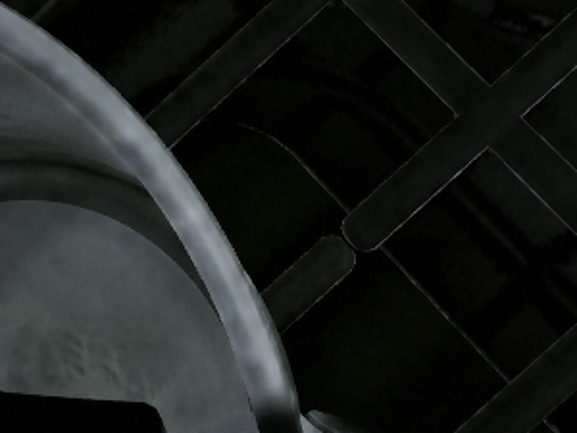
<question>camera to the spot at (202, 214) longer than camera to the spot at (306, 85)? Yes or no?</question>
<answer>No</answer>
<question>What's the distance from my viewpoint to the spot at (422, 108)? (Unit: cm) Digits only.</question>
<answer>23.2</answer>
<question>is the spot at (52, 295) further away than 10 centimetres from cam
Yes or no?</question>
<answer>Yes</answer>
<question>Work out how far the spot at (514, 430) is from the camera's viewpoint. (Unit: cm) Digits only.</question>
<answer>16.0</answer>
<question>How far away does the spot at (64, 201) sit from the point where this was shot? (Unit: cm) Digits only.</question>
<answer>16.2</answer>
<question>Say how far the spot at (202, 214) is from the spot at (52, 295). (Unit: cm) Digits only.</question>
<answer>9.7</answer>
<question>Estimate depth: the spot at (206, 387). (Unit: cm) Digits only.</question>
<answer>15.2</answer>
